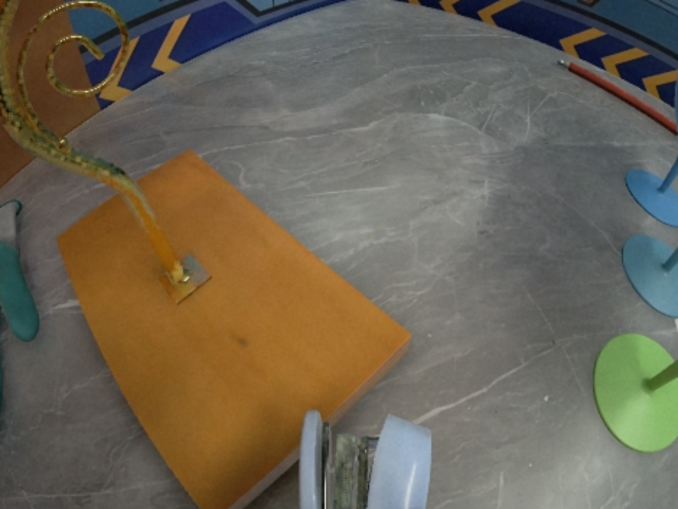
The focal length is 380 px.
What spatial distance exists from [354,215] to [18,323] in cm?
22.9

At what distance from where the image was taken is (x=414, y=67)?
386 mm

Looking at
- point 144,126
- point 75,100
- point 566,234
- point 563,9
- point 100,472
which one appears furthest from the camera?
point 563,9

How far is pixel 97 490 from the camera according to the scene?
5.35 inches

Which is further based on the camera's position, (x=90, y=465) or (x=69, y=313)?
(x=69, y=313)

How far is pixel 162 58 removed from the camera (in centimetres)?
43.4

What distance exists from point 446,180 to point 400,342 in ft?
0.471

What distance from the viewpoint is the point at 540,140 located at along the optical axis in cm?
29.8

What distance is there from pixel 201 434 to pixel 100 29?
1.517 feet

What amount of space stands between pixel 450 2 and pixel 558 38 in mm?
221

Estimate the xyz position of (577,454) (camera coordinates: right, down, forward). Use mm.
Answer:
(115, 98, 140)

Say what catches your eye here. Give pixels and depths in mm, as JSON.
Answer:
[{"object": "wine glass rack", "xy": [270, 329], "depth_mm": 169}]

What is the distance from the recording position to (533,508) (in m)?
0.127

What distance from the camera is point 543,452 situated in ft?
0.471

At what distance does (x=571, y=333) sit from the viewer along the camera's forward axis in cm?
18.2

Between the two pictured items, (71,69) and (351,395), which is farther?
(71,69)

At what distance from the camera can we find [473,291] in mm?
202

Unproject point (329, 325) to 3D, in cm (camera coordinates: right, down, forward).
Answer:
(-0.4, 3.2, 16.9)
